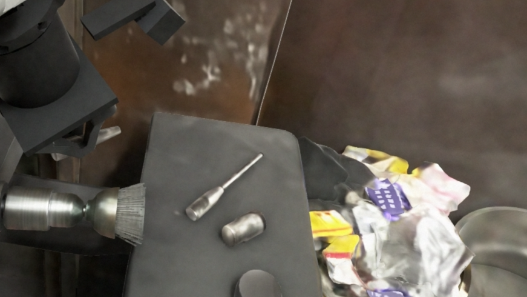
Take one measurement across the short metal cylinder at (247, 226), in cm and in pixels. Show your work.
Physical size: about 4.3 cm
Edge pixels: (223, 239), (264, 217)
Apparent size = sqrt((264 - 223)^2 + (239 - 217)^2) = 47 px
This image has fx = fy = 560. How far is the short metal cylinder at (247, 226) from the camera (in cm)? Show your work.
Depth = focal length * physical size / apparent size = 560 * 4.3 / 47 = 51.2 cm
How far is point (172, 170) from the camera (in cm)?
58.2
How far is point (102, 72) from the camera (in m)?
0.67
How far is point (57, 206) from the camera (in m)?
0.47
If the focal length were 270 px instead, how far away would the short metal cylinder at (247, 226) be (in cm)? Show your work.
Depth = focal length * physical size / apparent size = 270 * 4.3 / 47 = 24.7 cm
